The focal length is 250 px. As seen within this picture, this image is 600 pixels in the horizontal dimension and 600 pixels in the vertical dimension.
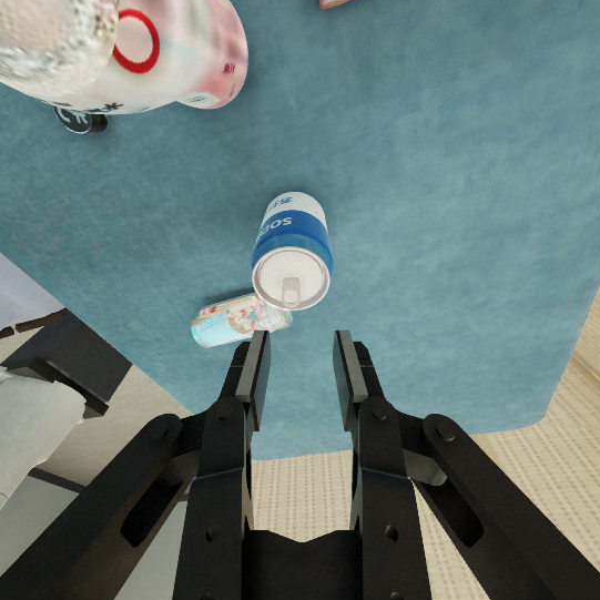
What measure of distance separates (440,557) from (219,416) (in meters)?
1.027

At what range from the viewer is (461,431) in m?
0.078

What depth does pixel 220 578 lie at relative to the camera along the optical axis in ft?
0.168

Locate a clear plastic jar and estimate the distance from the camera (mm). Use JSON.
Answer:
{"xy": [209, 331], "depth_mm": 304}

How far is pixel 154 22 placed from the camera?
0.062m

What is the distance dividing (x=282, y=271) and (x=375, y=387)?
0.102 meters

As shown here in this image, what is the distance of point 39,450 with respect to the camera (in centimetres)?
42.8

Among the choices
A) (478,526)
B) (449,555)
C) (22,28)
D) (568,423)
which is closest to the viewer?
(22,28)

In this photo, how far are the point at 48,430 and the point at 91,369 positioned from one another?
0.105 meters

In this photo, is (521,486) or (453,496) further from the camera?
(521,486)

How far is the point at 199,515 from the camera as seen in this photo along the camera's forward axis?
5.9 cm

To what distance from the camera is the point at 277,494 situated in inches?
37.51

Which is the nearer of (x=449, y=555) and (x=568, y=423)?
(x=449, y=555)

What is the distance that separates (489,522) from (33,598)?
9.6 cm

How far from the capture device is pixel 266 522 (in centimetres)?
90.4

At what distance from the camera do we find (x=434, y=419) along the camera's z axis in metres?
0.081

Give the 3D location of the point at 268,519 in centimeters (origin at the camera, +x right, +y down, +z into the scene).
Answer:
(-10.5, 72.3, 90.8)

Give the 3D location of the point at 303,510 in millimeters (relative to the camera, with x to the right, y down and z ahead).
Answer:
(11, 690, 900)
